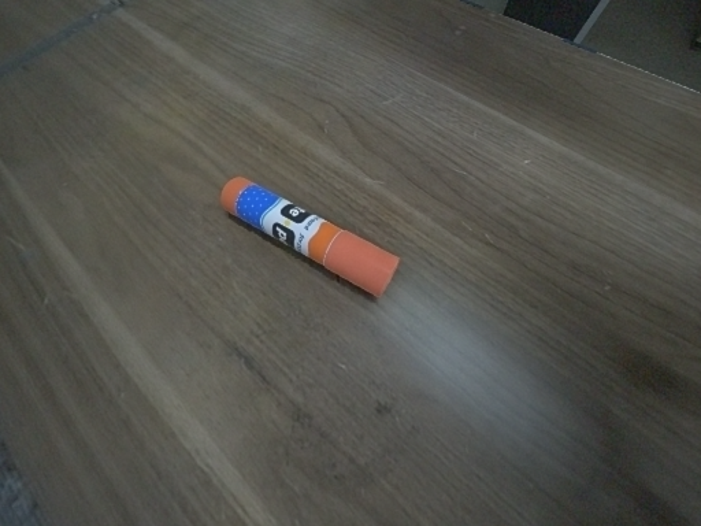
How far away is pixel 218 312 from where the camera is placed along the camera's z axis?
15.0 cm

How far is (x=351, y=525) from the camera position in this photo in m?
0.114

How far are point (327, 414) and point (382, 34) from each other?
0.305 m

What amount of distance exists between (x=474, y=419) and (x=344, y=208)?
140mm

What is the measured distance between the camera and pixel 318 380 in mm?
135

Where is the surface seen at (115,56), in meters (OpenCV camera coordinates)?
(-0.224, -0.196, 0.238)

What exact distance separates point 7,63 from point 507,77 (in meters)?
0.465

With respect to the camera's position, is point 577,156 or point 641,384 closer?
point 641,384

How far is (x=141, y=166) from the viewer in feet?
0.628

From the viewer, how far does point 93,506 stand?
0.400 feet

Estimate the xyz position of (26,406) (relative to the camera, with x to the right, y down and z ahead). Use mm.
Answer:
(-180, 79, 139)

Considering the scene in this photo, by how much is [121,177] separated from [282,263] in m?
0.149

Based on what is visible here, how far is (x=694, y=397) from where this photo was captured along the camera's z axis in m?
0.123

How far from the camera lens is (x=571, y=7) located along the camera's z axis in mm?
422

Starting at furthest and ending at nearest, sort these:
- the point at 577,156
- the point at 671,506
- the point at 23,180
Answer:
the point at 23,180 > the point at 577,156 > the point at 671,506

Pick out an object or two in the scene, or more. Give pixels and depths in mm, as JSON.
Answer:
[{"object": "glue stick", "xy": [275, 213], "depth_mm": 144}, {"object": "orange cylinder", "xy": [371, 260], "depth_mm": 130}]

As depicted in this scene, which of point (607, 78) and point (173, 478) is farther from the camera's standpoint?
point (607, 78)

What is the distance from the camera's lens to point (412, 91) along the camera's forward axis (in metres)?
0.202
